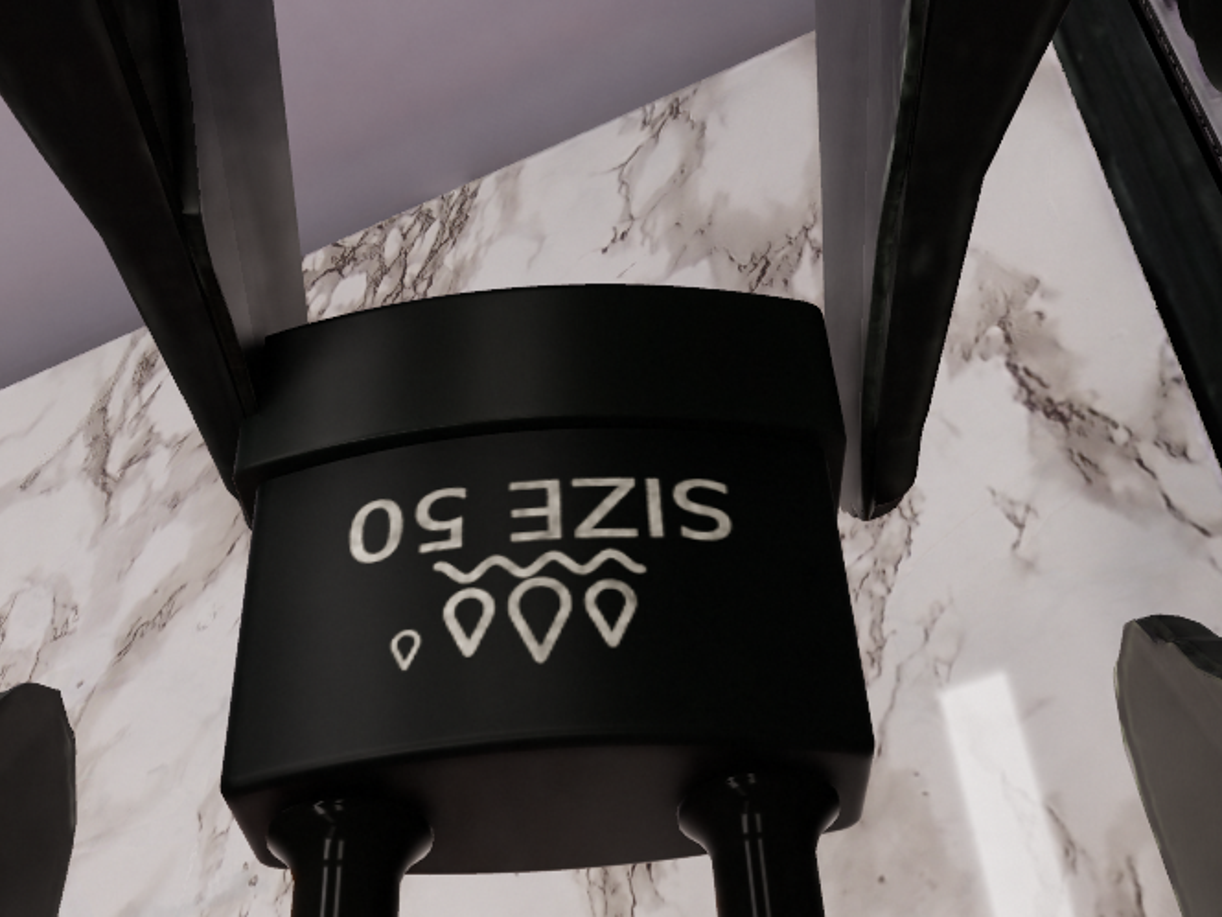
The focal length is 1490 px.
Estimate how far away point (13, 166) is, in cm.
77.6
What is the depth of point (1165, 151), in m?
0.525
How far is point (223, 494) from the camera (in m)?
0.662
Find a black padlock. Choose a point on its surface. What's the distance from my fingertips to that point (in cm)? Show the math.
Where the fingertips would meet: pixel (593, 621), depth ≈ 14.0 cm
Black padlock: pixel (427, 619), depth ≈ 12.2 cm
Ahead = object depth - fingertip depth = 12.2 - 14.0 = -1.8 cm
Right of the fingertips ≈ -1.3 cm
Down from the fingertips ≈ -0.3 cm
Straight-line distance = √(ahead² + right² + down²) = √((-1.8)² + (-1.3)² + (-0.3)²) = 2.2 cm
